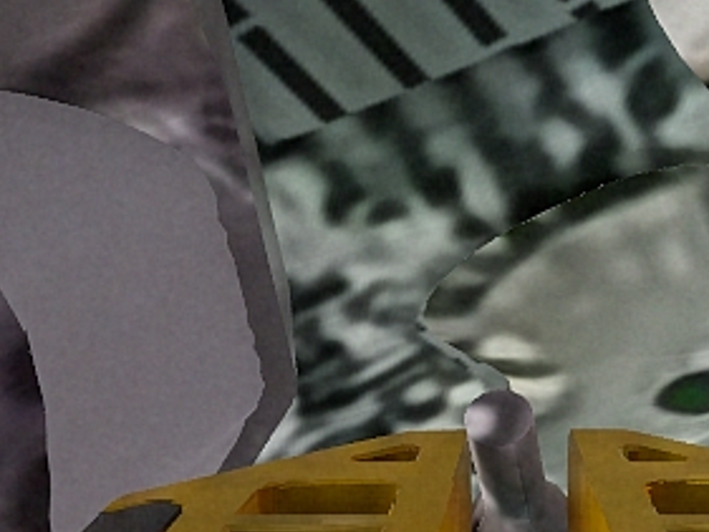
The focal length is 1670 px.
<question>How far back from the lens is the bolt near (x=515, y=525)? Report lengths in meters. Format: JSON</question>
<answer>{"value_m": 0.150}</answer>
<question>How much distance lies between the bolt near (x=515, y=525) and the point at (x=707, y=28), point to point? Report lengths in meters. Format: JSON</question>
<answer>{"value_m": 0.093}</answer>
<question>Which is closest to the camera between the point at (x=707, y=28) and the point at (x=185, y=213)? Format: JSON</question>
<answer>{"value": "point at (x=707, y=28)"}</answer>
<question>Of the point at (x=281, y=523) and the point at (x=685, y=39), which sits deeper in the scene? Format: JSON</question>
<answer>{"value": "point at (x=685, y=39)"}</answer>
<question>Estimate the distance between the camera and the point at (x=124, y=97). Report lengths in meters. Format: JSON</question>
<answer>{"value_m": 0.256}</answer>
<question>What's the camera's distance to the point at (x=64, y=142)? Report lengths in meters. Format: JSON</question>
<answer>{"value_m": 0.254}</answer>
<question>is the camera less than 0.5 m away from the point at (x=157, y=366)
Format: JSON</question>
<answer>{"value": true}</answer>
